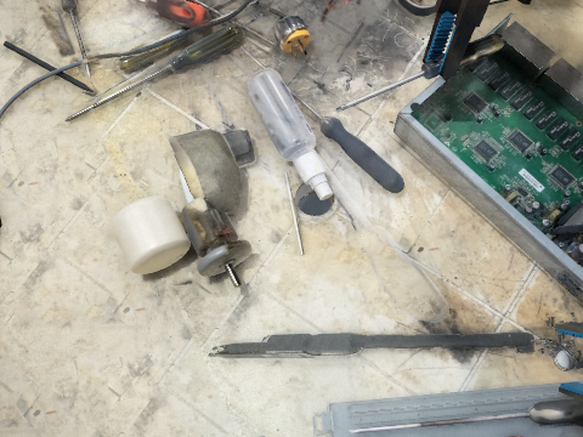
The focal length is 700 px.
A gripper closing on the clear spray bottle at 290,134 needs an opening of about 1.6 inches.
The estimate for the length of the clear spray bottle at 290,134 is 4.0 inches.
